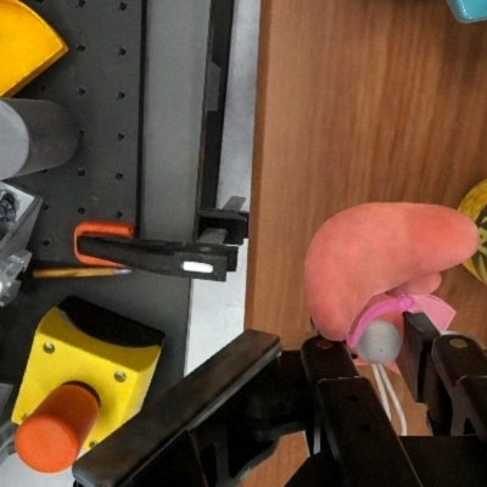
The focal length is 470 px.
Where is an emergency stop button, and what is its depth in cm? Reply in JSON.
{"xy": [80, 384], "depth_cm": 29.8}
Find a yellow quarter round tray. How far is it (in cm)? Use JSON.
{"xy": [9, 50], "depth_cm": 28.7}
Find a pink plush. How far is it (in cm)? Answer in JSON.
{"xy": [376, 242], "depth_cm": 13.1}
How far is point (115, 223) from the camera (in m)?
0.313
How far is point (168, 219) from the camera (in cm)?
32.6
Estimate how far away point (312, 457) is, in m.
0.097
